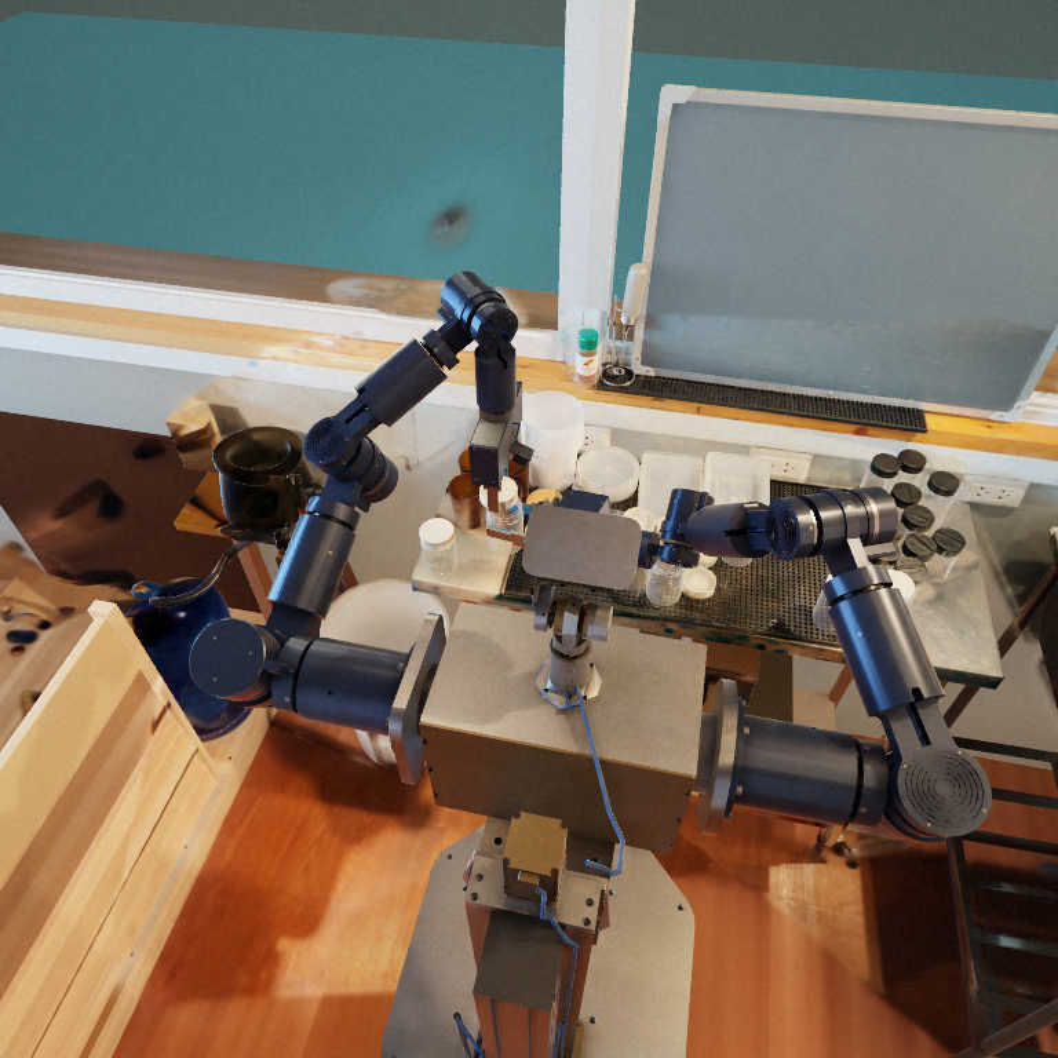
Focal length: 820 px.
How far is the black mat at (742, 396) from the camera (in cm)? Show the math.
Physical span ≈ 62.1 cm
Endpoints: (599, 377), (926, 421)
Span in the image = √((926 − 599)² + (421 − 377)²) = 330 px
Depth = focal length × physical span ÷ span in the image = 820 × 62.1 ÷ 330 = 154.3 cm
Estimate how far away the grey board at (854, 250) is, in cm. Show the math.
Physical span ≈ 52.0 cm
Endpoints: (838, 398), (872, 100)
Span in the image = √((872 − 838)² + (398 − 100)²) = 300 px
Depth = focal length × physical span ÷ span in the image = 820 × 52.0 ÷ 300 = 142.1 cm
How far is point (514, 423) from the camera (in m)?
1.211
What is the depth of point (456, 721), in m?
0.863
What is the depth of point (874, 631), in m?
0.884
